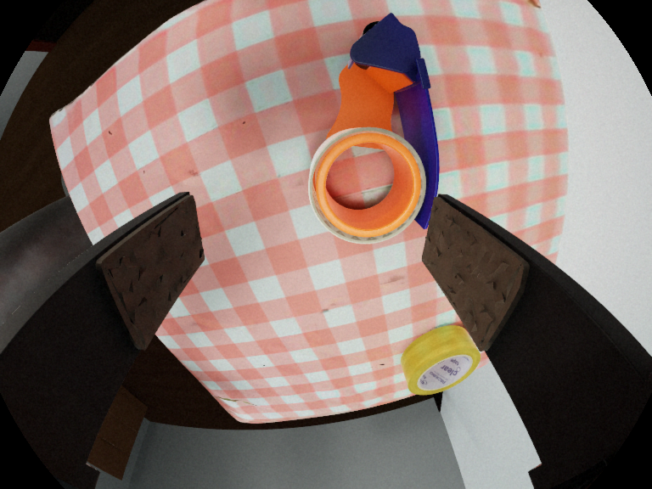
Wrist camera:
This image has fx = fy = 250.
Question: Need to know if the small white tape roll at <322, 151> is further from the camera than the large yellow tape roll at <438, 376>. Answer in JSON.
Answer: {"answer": false}

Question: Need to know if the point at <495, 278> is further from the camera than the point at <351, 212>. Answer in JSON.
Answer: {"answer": false}

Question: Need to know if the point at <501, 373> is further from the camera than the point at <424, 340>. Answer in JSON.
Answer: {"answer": false}

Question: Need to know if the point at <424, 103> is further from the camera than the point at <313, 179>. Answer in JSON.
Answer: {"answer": false}

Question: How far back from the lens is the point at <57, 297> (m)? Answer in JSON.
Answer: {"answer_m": 0.022}

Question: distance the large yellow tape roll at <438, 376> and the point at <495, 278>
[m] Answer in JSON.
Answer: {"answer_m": 0.353}

